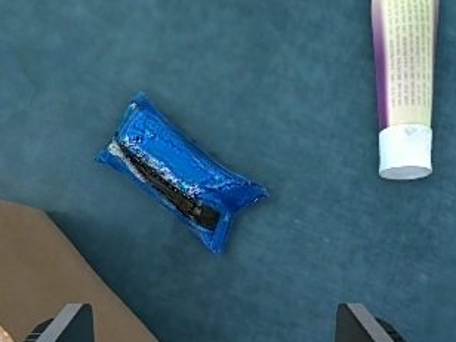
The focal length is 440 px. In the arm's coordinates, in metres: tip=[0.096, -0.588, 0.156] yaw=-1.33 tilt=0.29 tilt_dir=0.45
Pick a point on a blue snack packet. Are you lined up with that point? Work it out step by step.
Blue snack packet: at (228, 193)
Where the gripper would land: (229, 288)
Offset right in the image ≈ 0.000 m
Offset up in the image ≈ 0.069 m
Image right, in the arm's axes = (cos(yaw), sin(yaw)) = (cos(-1.33), sin(-1.33)) = (0.238, -0.971)
Image up, in the arm's axes = (-sin(yaw), cos(yaw)) = (0.971, 0.238)
Move = offset right · image right + offset up · image up = 0.000 · (0.238, -0.971) + 0.069 · (0.971, 0.238) = (0.067, 0.016) m
Target = tip + move = (0.096, -0.588) + (0.067, 0.016) = (0.163, -0.572) m
Distance to move = √(0.067² + 0.016²) = 0.069 m
Lined up (within 0.02 m)? 0.069 ≥ 0.02, so no
